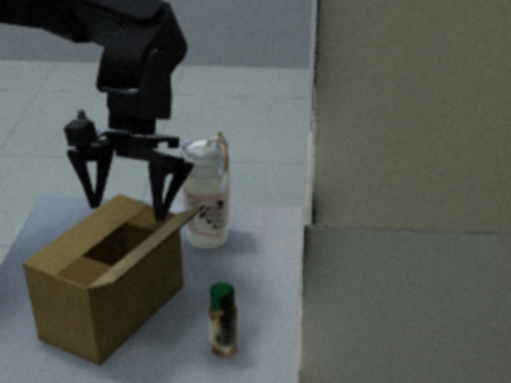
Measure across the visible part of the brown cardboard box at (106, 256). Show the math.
Real span ≈ 16.5 cm
Opposite edges: (75, 224), (157, 310)
Span in pixels = √((157 − 75)² + (310 − 224)²) = 119 px
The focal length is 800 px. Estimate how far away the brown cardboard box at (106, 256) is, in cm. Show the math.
Distance = focal length × real span ÷ span in pixels = 800 × 16.5 ÷ 119 = 110.9 cm
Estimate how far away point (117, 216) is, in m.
1.097
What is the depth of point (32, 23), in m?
1.102
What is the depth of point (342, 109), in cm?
49.9
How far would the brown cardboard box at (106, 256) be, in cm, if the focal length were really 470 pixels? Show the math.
Distance = focal length × real span ÷ span in pixels = 470 × 16.5 ÷ 119 = 65.2 cm
